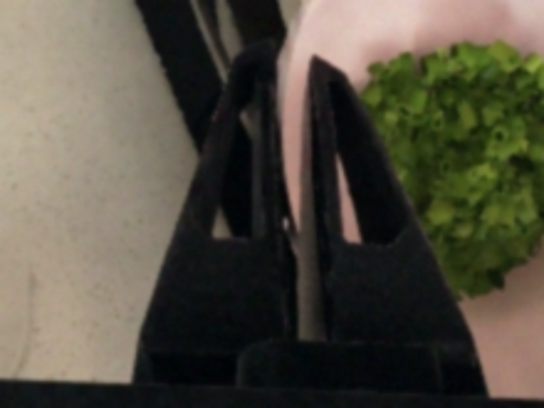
Question: How far from the green chopped scallions near column 453, row 181 is the point at column 216, row 327 in cm?
Answer: 10.4

Question: How far from the point at column 30, row 253 is the point at column 105, row 374 in cm?
Answer: 8.6

Question: How far from the point at column 30, row 77 is the point at column 488, row 174 in cm?
Answer: 34.6

Question: How far from the point at column 186, row 332 is the point at column 134, row 327 in cm?
Answer: 30.9

Question: Guess how far the green chopped scallions near column 453, row 181 is from the lens. (in cm)
Answer: 15.6

Question: Range to the point at column 216, row 327 in cm?
Answer: 6.9

